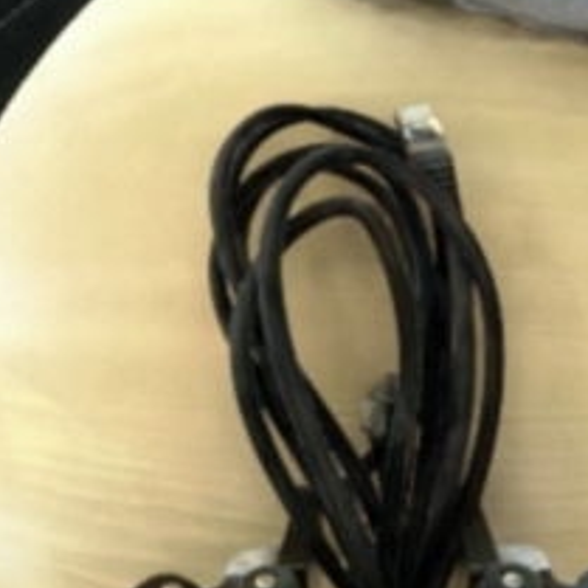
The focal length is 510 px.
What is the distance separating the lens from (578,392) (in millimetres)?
145

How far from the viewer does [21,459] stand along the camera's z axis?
0.552ft

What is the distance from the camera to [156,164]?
7.42 inches

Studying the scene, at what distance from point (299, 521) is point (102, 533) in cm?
9.0

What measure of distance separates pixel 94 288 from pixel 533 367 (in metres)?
0.157

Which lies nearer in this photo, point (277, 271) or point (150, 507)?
point (277, 271)

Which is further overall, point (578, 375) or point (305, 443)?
point (578, 375)

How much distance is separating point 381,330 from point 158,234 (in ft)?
0.285

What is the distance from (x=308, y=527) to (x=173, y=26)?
211 mm

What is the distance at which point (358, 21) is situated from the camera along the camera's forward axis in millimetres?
193

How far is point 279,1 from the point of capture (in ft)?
0.664

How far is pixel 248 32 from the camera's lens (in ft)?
0.655

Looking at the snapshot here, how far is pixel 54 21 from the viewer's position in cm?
56.3

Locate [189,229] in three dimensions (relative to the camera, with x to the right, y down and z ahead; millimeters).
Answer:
(-38, -23, 179)

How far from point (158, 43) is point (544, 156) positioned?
6.80 inches

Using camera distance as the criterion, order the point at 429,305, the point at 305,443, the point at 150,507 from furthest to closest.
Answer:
1. the point at 150,507
2. the point at 429,305
3. the point at 305,443

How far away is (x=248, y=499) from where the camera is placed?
154 mm

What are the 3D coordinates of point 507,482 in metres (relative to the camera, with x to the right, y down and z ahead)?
(0.066, 0.061, 0.142)

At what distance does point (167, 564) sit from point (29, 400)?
0.078 metres

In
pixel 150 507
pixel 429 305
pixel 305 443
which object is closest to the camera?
pixel 305 443

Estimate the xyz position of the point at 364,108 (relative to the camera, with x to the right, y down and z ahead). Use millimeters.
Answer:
(25, -71, 182)

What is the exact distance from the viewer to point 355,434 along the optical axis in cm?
15.4

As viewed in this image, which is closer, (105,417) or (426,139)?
(426,139)
